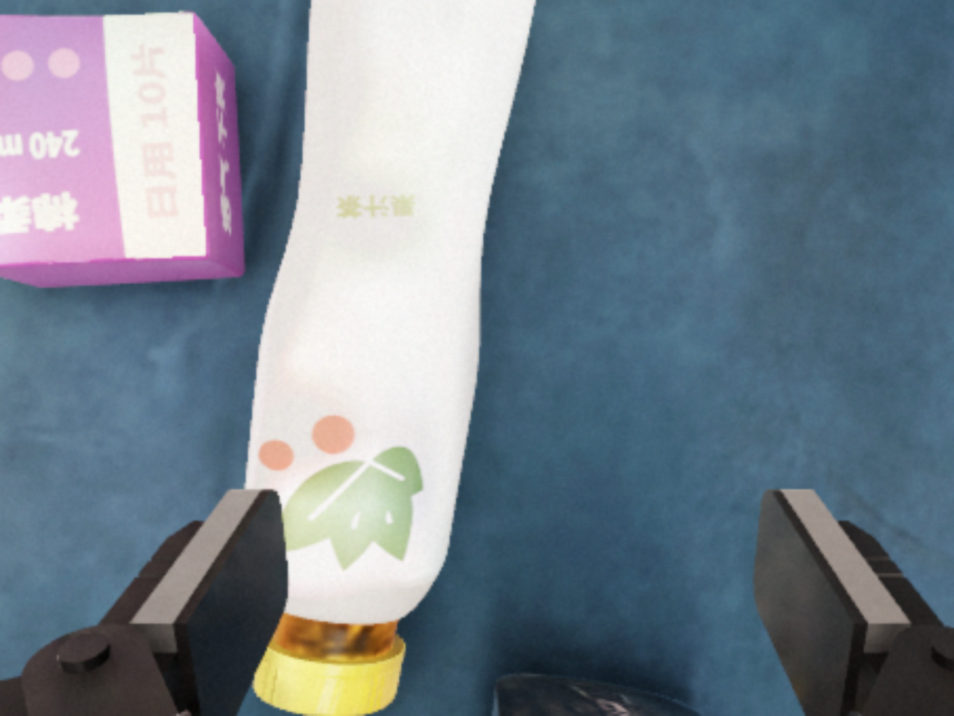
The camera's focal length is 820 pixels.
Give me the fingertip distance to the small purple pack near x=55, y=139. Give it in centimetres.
17.5 centimetres
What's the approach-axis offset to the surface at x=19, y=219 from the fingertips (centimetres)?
10.1 centimetres
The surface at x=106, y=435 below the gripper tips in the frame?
no
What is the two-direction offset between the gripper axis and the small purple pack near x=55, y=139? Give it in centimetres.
left: 12.5 centimetres, then up: 5.7 centimetres
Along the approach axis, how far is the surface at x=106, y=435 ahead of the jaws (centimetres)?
11.8 centimetres
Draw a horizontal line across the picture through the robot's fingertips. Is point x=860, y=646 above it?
no
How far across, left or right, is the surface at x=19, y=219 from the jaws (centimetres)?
left: 13.4 centimetres
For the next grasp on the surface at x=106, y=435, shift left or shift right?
left
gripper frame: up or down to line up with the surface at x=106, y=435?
down
